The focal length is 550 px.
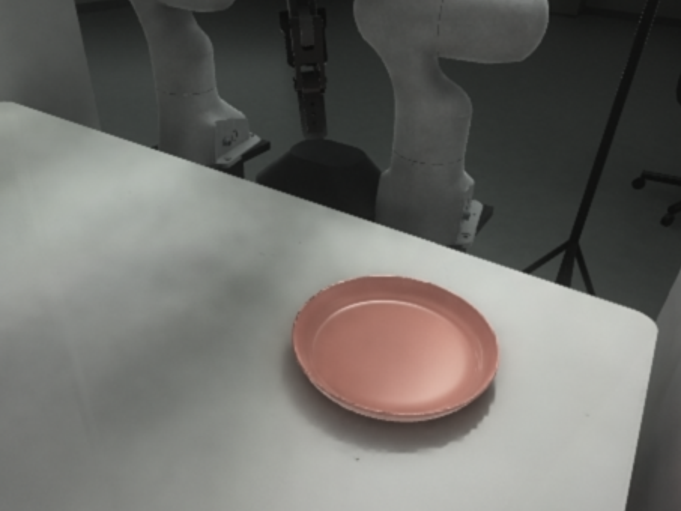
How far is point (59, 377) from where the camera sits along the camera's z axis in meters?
0.505

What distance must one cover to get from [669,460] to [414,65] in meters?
0.550

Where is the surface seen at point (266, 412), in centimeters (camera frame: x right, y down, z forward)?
(-6.4, 13.7, 48.2)

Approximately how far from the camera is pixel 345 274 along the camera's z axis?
2.174 ft

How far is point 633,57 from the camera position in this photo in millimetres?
1154

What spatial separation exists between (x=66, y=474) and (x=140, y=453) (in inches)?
2.11

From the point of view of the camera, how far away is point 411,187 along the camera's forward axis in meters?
0.831

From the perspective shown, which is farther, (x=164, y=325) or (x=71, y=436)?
(x=164, y=325)

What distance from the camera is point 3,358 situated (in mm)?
523

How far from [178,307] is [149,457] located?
191 mm

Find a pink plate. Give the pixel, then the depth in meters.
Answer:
[417,350], 0.549 meters

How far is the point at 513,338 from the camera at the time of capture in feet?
1.895

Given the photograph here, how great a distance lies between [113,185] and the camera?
0.827m

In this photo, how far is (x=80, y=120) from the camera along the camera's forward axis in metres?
1.296

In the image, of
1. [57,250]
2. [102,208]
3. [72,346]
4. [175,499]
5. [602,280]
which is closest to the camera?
[175,499]

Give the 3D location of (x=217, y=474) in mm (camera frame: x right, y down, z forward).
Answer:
(-96, 170, 429)

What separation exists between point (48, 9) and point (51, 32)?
0.043 m

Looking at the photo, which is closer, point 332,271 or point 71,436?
point 71,436
